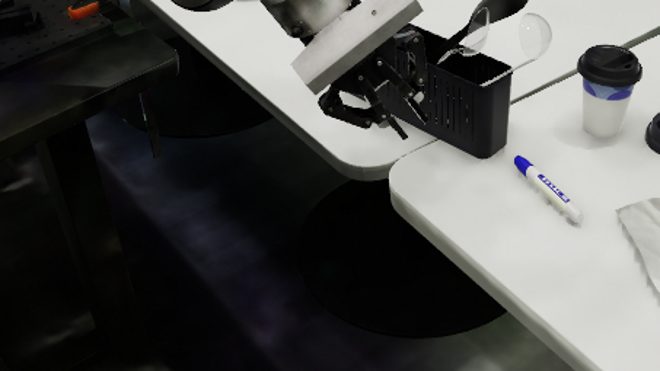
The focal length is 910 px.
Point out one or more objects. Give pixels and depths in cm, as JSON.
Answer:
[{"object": "paper cup", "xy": [608, 120], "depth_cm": 112.7}, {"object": "marker", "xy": [568, 210], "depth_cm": 102.7}, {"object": "clear utensil", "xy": [477, 41], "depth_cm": 106.3}]

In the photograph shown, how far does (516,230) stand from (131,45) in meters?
0.631

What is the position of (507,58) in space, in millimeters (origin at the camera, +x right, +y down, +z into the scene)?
(260, -186, 1308)

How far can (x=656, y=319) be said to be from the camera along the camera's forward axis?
91.2cm

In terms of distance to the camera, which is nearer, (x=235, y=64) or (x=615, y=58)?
(x=615, y=58)

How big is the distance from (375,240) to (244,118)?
61.6 centimetres

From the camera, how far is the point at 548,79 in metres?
1.261

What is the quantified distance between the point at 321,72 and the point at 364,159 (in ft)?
1.031

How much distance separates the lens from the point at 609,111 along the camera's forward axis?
1.117 m

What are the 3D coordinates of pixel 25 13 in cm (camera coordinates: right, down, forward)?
(-43.2, -24.6, 133.4)

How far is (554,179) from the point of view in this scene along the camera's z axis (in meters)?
1.092

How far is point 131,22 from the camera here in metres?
1.379

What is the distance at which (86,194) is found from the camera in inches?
64.22

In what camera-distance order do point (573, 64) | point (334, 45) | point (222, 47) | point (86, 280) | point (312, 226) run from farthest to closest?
point (312, 226) → point (86, 280) → point (222, 47) → point (573, 64) → point (334, 45)

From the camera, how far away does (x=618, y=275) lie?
96.2 cm

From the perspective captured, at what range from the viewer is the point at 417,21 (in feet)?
4.624

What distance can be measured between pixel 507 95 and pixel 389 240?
1.009 meters

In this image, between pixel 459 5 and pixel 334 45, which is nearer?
pixel 334 45
